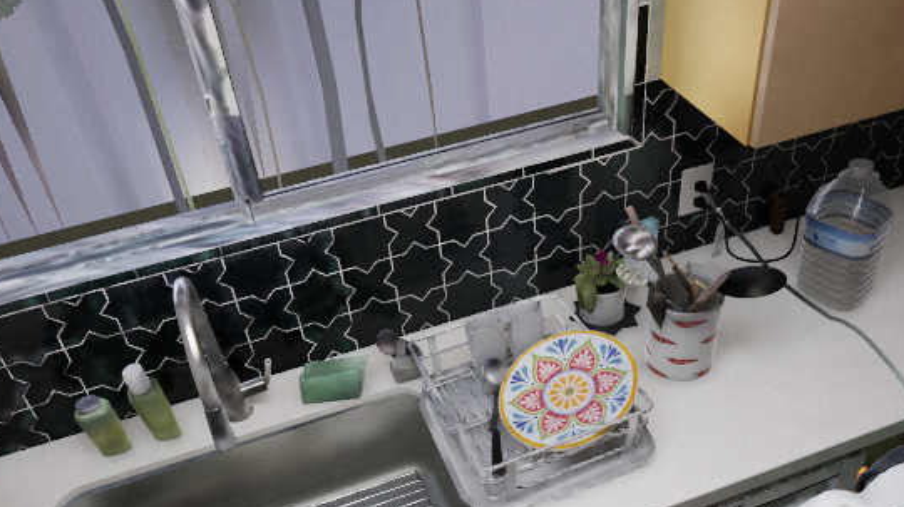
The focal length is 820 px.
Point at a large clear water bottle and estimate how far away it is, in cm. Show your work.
Pixel: (827, 260)
Opposite edges: (823, 304), (859, 179)
Span in the image = sqrt((859 - 823)**2 + (304 - 179)**2) = 130 px
True span ~ 27.4 cm
Depth = focal length * true span / span in the image = 820 * 27.4 / 130 = 172.8 cm
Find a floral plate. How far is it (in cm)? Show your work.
Pixel: (563, 399)
Opposite edges: (499, 409), (634, 358)
Span in the image = sqrt((634 - 499)**2 + (409 - 358)**2) = 144 px
True span ~ 26.1 cm
Depth = focal length * true span / span in the image = 820 * 26.1 / 144 = 148.6 cm
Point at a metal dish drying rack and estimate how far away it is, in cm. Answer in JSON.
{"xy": [513, 489], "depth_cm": 140.8}
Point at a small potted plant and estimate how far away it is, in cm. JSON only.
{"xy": [603, 283], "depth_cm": 168.6}
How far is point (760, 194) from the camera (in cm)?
193.0
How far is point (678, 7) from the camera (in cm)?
151.1
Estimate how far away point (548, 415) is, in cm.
148.9
